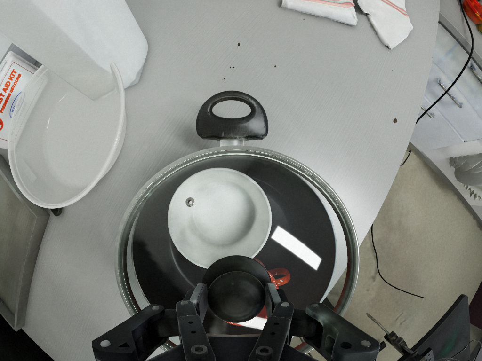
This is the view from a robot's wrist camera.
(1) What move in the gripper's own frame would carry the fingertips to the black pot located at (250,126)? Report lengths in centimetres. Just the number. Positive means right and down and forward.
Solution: [1.4, -15.5, 6.8]
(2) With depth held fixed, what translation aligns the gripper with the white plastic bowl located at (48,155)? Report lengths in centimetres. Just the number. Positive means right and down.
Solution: [-37.5, -14.8]
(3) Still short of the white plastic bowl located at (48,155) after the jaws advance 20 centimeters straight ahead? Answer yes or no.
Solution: No
